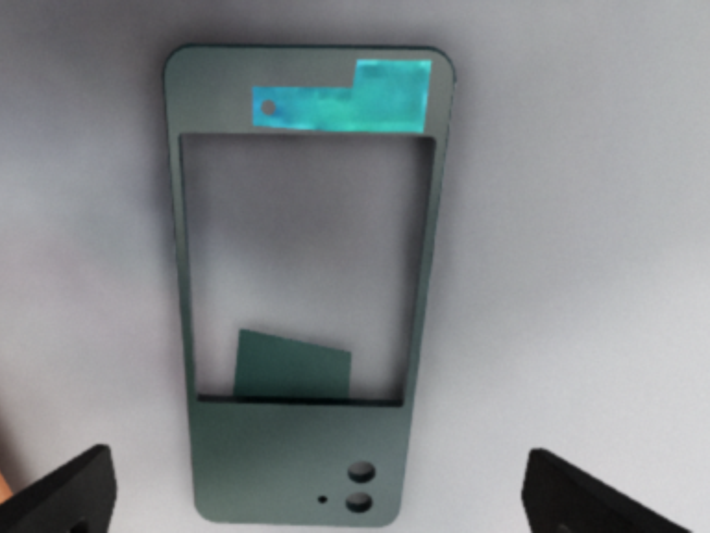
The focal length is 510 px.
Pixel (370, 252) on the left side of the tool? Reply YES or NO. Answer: NO
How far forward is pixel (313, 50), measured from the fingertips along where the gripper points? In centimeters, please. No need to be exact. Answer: About 5 cm along the axis.
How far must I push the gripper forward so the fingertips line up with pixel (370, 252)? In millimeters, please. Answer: Still 56 mm.
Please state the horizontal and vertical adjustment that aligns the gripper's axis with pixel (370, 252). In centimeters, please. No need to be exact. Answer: The gripper should go 2 cm right and 3 cm up.
